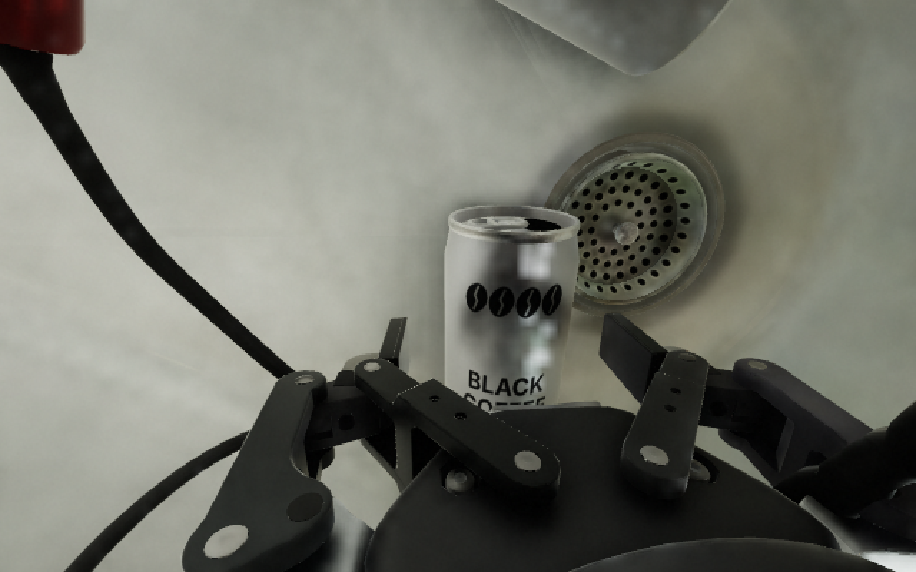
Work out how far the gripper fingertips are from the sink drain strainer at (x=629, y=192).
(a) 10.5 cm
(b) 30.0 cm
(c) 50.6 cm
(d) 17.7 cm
a
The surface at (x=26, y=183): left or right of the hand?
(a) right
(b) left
b
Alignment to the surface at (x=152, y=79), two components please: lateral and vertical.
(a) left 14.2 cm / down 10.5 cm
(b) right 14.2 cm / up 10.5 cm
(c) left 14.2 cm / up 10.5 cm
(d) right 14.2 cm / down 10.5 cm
c
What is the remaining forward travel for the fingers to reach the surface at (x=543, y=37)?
2.1 cm
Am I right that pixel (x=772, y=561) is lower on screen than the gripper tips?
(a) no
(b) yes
b
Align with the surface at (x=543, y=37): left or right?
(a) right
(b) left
a
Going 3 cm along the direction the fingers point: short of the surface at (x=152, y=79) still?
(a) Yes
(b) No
b
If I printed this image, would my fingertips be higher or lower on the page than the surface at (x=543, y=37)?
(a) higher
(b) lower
b
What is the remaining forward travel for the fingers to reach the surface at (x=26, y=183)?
1.8 cm
